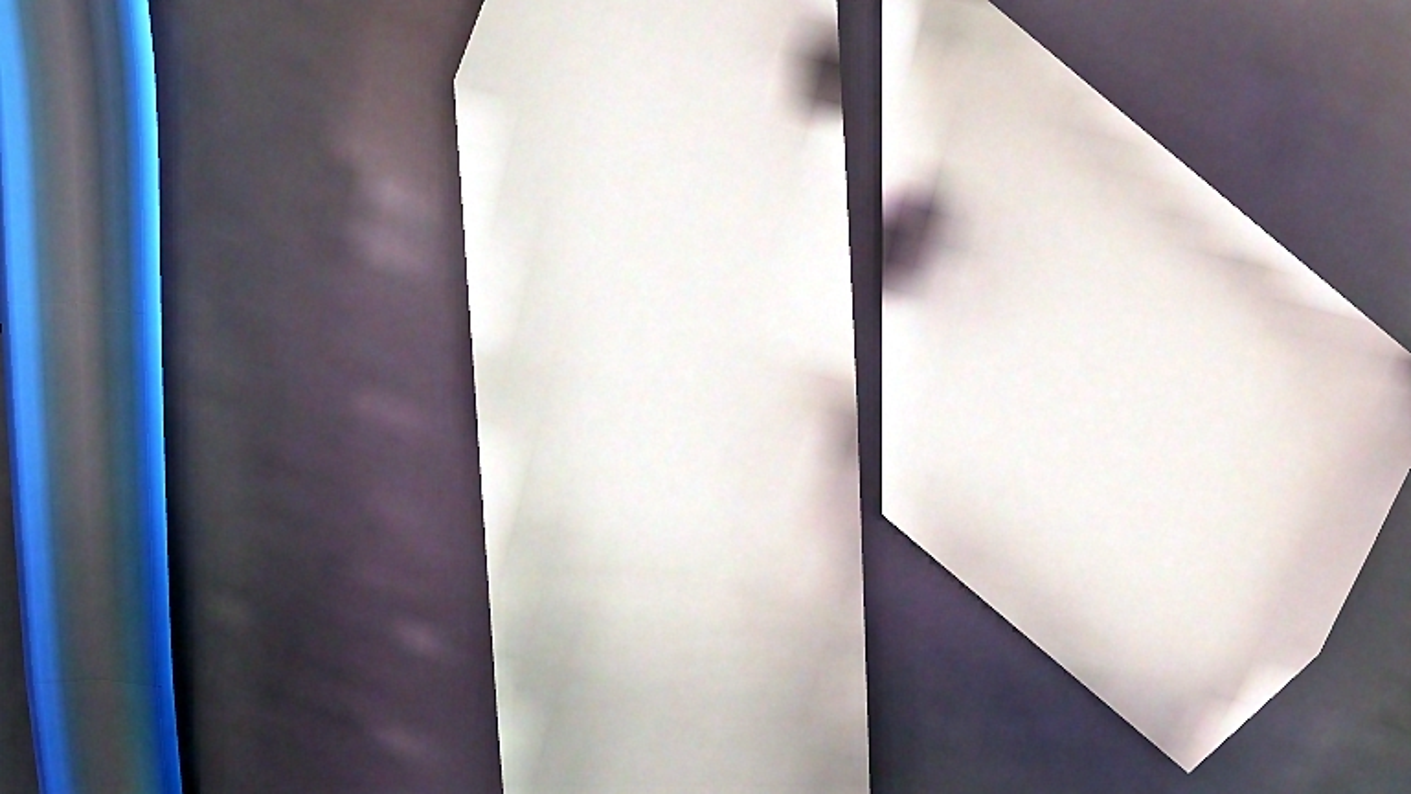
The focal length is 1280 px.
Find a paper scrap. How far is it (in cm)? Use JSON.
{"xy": [1244, 445], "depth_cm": 11.3}
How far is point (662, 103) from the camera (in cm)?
10.2
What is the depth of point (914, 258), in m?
0.108
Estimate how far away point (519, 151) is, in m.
0.103
